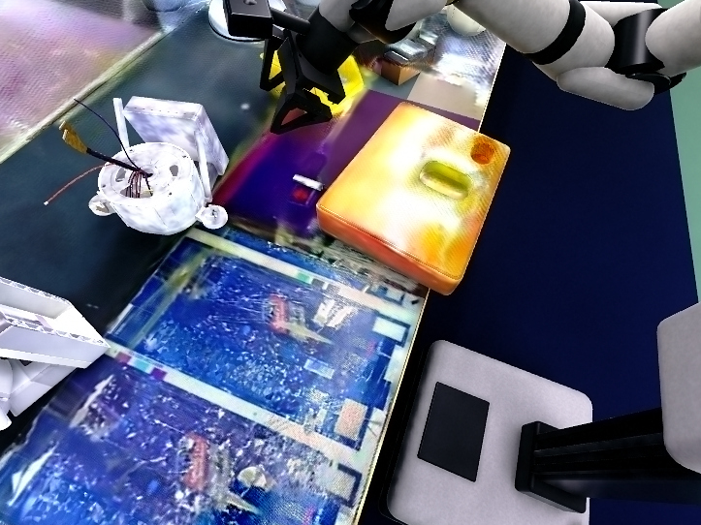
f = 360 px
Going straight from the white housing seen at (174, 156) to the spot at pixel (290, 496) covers 46.1 cm.
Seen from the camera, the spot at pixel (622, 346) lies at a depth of 127.9 cm.
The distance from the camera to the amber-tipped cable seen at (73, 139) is 39.7 cm.
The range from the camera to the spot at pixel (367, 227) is 50.4 cm.
